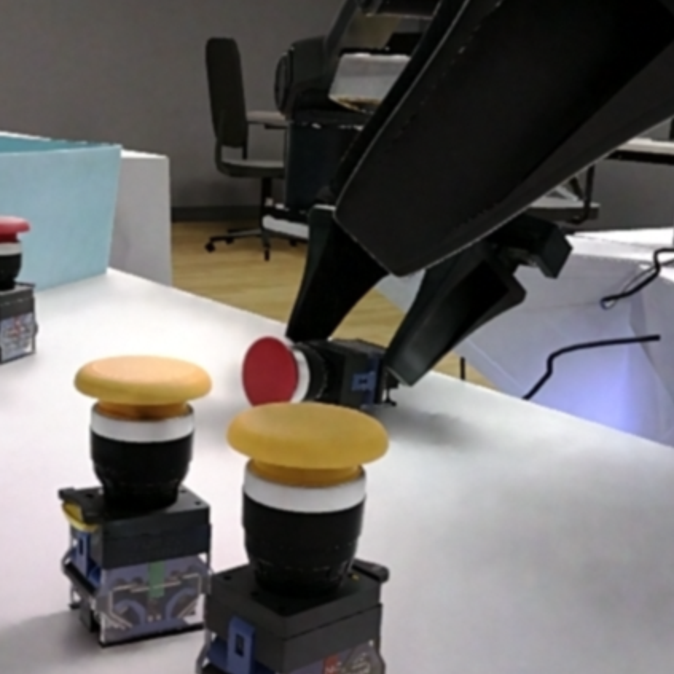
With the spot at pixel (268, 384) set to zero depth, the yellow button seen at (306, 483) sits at -11.0 inches.
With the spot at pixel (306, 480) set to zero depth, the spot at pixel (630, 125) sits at -2.0 inches.
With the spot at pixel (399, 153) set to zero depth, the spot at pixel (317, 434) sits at 1.5 inches.
